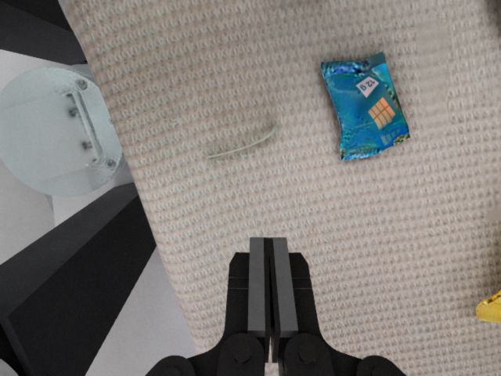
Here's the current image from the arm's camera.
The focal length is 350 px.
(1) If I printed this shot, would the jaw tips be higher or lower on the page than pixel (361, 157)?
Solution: Lower
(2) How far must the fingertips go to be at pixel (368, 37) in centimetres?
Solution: Approximately 25.7 centimetres
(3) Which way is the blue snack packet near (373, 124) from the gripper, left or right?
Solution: Right
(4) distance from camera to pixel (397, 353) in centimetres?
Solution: Approximately 38.3 centimetres
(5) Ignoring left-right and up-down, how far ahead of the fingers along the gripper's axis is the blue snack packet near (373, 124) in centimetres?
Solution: Approximately 18.5 centimetres
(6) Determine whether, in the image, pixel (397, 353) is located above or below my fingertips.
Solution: Below
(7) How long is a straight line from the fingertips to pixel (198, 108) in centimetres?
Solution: Approximately 21.4 centimetres
